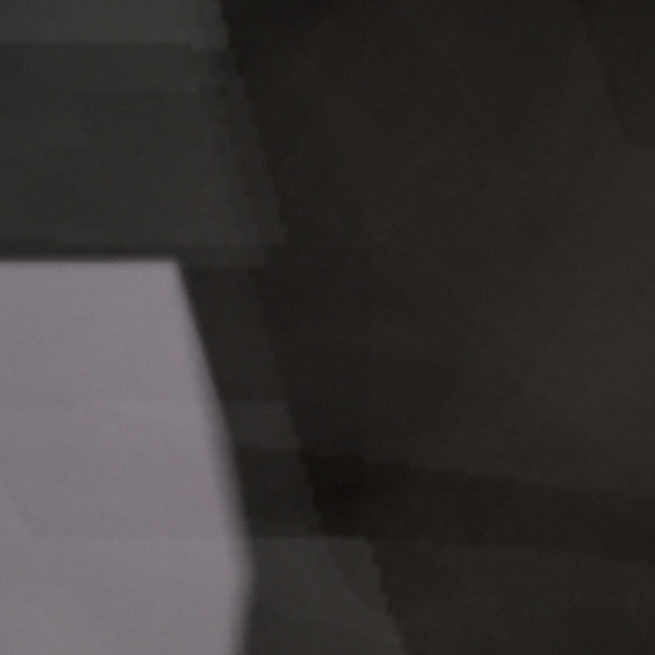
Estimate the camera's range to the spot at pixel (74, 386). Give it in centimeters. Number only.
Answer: 2.2
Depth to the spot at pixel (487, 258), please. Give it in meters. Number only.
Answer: 0.021
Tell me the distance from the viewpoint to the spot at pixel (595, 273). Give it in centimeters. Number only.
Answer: 2.2
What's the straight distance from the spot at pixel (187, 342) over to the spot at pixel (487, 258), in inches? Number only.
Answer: 0.4
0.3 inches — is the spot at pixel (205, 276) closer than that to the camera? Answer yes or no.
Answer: no
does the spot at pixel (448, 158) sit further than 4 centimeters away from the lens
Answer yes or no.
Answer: no
